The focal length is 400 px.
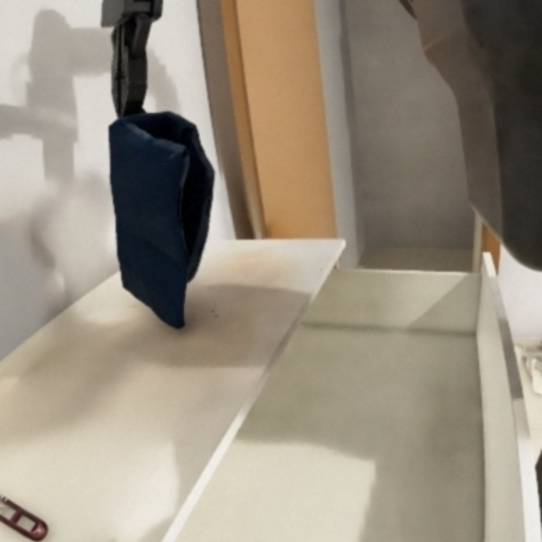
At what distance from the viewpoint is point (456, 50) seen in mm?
232

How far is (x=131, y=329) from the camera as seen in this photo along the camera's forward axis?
55.5cm

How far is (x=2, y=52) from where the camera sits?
50.1 centimetres

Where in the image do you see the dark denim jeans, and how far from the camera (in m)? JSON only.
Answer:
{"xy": [170, 146], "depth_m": 0.406}

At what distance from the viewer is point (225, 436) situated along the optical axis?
1.115ft

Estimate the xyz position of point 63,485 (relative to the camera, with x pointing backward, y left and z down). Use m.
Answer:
(-0.301, 0.200, 0.192)

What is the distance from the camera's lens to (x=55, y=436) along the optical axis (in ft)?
1.192

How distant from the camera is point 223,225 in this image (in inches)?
48.58

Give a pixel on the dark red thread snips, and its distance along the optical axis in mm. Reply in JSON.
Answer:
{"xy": [39, 534], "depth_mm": 241}

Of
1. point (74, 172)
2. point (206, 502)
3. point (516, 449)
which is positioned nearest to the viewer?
point (516, 449)

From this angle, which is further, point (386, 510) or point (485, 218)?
point (386, 510)

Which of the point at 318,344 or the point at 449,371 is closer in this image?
the point at 449,371

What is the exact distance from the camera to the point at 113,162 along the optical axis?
46.7 centimetres

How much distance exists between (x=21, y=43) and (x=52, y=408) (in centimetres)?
59.5

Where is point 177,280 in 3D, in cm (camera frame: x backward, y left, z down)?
(-48.1, 11.5, 1.1)

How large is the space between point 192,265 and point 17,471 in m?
0.370

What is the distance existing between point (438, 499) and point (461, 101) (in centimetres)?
44.5

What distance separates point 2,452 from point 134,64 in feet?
1.548

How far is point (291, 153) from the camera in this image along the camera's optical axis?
1541mm
